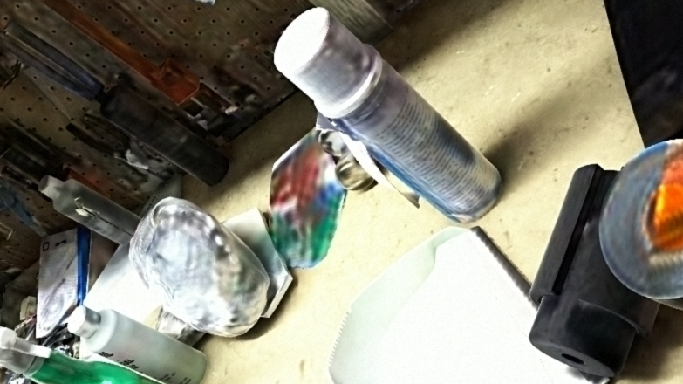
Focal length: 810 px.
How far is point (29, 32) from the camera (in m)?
0.994
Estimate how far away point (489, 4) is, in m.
0.937
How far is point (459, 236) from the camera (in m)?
0.799
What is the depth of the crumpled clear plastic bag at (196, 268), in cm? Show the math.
Physical size ≈ 17.9 cm
Edges: (140, 221), (258, 319)
Size in the image = sqrt((258 - 140)^2 + (319 - 221)^2) = 153 px
Distance = focal length * physical size / size in the image = 810 * 17.9 / 153 = 94.8 cm
